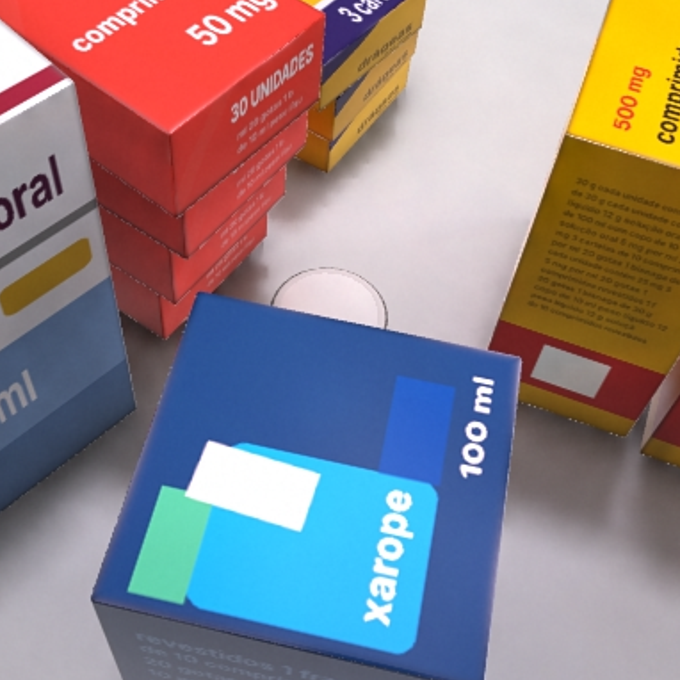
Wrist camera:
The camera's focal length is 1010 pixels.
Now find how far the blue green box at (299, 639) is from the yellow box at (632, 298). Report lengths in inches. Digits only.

6.1

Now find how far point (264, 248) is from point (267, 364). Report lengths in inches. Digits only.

7.1

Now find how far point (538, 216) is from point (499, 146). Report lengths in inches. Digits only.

5.6

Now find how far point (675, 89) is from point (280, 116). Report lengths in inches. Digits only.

3.9

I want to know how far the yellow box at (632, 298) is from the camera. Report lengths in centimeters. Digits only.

27.5

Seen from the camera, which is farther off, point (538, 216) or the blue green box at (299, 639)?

point (538, 216)

